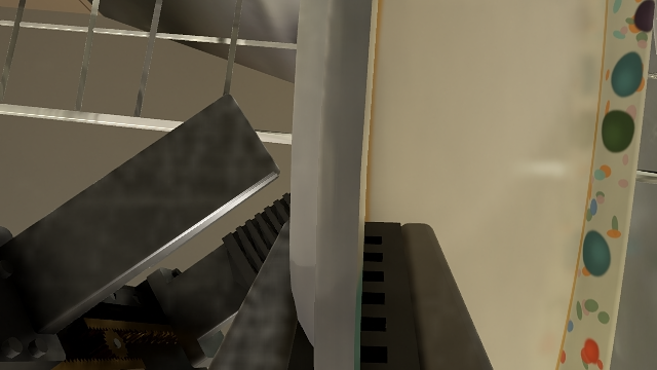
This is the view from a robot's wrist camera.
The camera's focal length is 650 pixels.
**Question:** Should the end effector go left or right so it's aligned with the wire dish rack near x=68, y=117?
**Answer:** left

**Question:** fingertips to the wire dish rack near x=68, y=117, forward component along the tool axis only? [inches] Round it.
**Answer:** 13

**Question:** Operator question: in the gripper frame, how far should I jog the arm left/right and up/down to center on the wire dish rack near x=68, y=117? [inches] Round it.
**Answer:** left: 7 / down: 2

